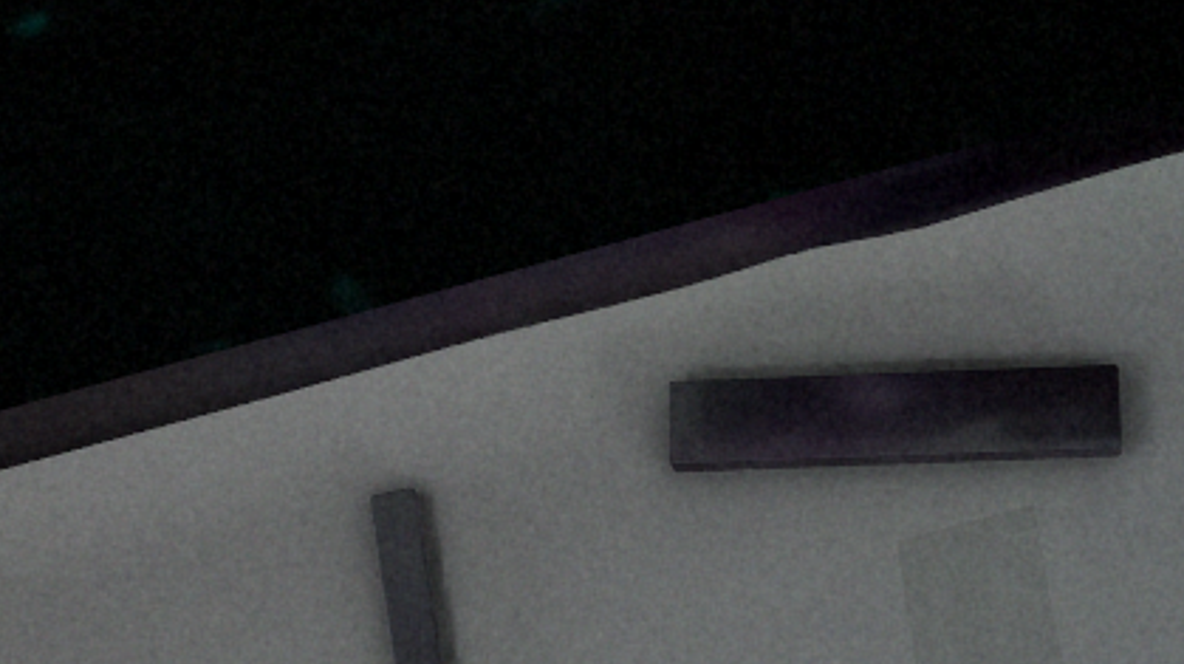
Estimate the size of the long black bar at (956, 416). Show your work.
True size ≈ 28.3 cm
Opposite edges: (670, 427), (1121, 410)
Size in the image = sqrt((1121 - 670)^2 + (427 - 410)^2) = 451 px
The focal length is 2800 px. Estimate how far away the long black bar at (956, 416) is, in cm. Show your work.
Distance = focal length * true size / size in the image = 2800 * 28.3 / 451 = 175.7 cm
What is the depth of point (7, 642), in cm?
178.2
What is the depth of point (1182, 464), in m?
1.763
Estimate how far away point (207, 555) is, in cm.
178.9
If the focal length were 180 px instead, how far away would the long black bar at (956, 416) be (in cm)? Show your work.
Distance = focal length * true size / size in the image = 180 * 28.3 / 451 = 11.3 cm
